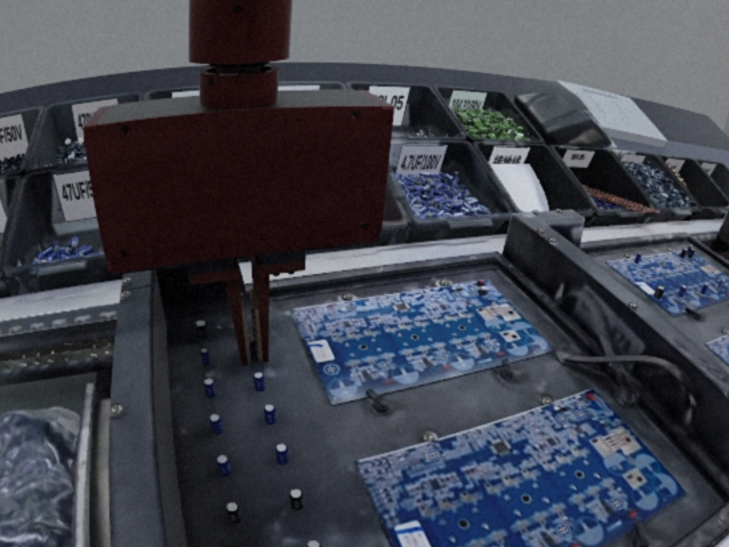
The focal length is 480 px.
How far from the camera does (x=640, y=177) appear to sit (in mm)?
607

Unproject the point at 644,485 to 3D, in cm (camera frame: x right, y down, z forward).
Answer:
(15.3, 11.6, 21.6)

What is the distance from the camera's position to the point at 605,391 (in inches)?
11.15

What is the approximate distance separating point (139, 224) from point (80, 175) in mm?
266

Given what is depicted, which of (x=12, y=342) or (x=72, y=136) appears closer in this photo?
(x=12, y=342)

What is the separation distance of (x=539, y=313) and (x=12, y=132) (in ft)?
1.929

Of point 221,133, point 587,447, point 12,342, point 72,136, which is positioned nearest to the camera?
point 221,133

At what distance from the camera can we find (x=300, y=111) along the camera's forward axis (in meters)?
0.206

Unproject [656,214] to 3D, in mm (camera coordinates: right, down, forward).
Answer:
(392, -84, 566)

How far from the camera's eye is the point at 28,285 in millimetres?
342

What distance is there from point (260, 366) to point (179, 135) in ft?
0.499

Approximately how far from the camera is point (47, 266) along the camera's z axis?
327 millimetres

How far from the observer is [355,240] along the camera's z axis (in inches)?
9.91

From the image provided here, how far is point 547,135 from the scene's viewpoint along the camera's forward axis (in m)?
0.627

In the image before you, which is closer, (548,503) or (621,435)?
(548,503)

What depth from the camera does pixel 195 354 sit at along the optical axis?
293 mm

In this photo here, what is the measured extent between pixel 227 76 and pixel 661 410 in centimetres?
31.1
